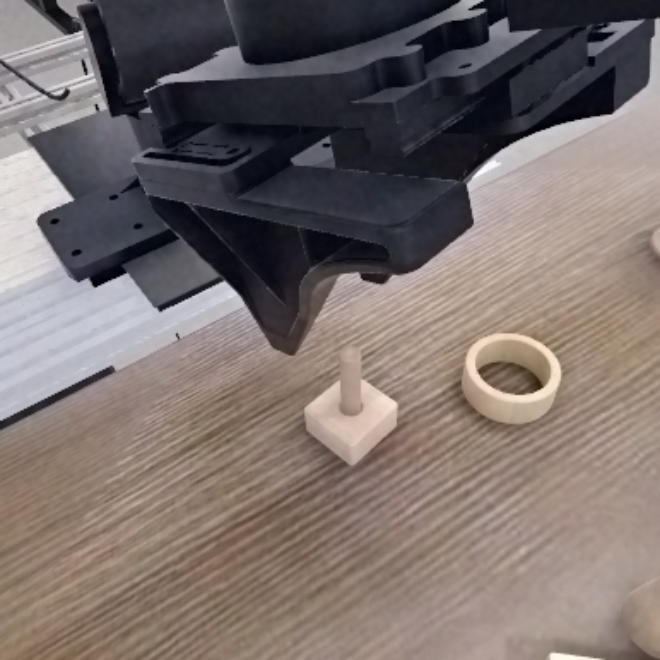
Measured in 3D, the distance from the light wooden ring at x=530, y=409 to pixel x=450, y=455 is 1.6 inches.
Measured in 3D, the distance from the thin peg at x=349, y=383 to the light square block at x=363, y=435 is 0.9 inches.
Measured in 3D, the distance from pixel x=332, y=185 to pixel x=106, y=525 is 7.3 inches.
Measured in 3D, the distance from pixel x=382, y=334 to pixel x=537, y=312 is 3.2 inches.
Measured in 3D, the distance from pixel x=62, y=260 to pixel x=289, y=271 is 8.9 inches.
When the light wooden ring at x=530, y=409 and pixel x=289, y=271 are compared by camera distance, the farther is the light wooden ring at x=530, y=409.
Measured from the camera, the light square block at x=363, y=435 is 10.3 inches away.
